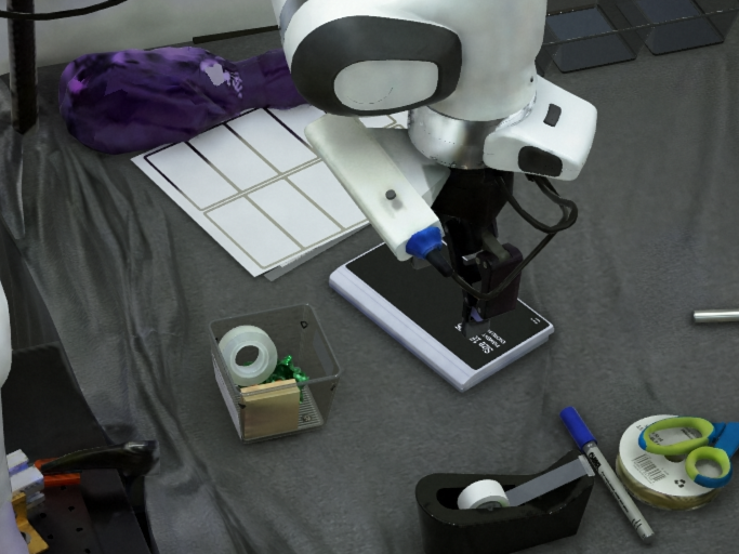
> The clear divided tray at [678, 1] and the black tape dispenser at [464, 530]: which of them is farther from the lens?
clear divided tray
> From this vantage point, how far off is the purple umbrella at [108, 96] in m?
2.37
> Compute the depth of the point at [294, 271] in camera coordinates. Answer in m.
2.28
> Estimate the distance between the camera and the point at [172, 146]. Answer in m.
2.40
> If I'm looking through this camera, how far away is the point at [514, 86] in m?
1.58
